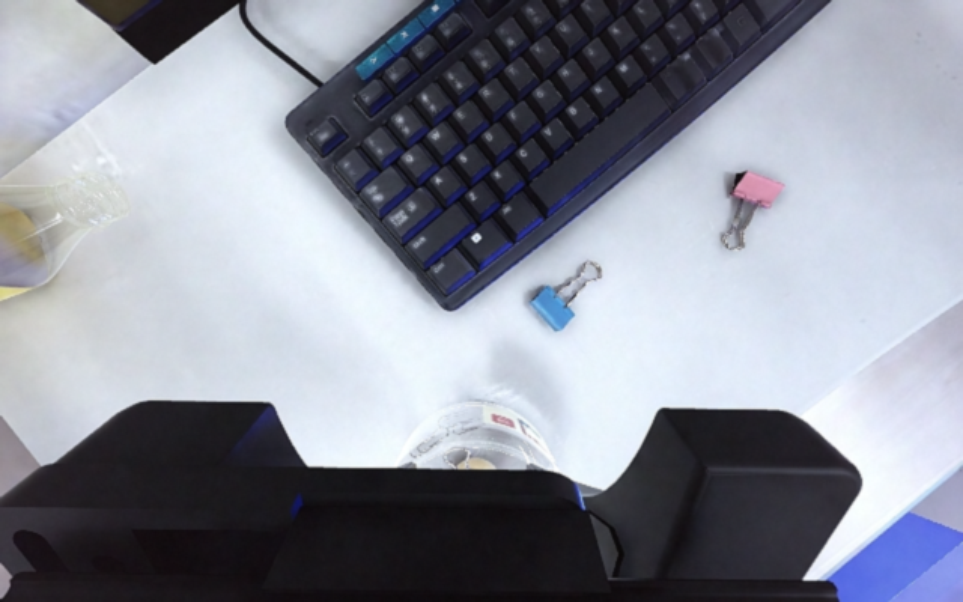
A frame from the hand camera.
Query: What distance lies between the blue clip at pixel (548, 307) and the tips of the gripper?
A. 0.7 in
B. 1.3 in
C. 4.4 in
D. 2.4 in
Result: C
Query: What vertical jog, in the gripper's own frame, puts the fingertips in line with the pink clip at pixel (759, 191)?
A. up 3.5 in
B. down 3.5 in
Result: A
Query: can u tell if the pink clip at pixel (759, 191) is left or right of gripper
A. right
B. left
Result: A
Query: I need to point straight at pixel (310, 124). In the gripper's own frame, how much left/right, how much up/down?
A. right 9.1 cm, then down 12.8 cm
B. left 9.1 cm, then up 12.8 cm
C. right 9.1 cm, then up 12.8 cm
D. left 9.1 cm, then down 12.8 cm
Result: B
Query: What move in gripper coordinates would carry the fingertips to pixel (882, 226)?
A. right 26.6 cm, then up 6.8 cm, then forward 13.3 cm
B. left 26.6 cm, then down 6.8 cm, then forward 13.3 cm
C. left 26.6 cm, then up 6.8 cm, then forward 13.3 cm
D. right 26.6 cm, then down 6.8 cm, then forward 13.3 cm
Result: A
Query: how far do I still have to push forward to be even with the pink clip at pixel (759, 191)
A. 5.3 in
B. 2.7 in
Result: A
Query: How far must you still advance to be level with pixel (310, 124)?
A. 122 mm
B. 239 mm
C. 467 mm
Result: A
